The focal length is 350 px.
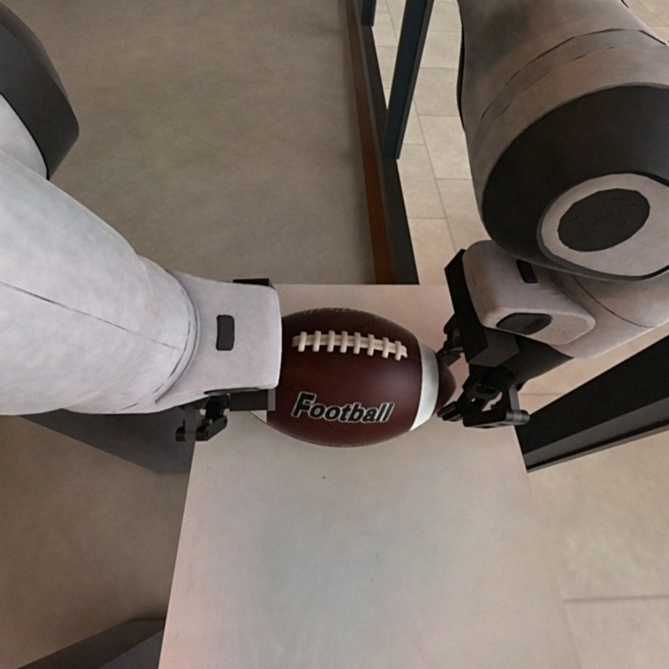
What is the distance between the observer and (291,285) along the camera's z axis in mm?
560

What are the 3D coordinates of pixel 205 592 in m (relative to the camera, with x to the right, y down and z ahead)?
(-0.132, 0.264, 0.361)

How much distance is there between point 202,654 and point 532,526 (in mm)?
370

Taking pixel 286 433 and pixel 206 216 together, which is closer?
pixel 286 433

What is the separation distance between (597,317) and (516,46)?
160 millimetres

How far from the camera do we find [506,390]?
31.0 centimetres

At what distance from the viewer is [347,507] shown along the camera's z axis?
0.406m

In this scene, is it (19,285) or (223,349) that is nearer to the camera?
(19,285)

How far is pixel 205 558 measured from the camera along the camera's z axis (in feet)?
1.231

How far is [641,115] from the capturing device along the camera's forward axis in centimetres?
13.0

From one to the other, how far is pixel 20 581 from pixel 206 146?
194.0 centimetres

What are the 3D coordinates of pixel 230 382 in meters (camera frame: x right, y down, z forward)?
(-0.060, 0.027, 0.202)

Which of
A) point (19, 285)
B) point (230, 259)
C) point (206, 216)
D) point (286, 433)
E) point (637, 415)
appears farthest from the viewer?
point (206, 216)

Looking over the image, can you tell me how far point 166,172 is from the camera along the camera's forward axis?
1.794 metres

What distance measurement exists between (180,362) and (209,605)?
0.310 m

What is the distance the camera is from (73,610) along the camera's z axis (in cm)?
91.8

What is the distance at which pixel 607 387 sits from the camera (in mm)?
404

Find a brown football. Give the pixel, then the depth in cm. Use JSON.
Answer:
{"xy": [347, 399], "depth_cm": 31.5}
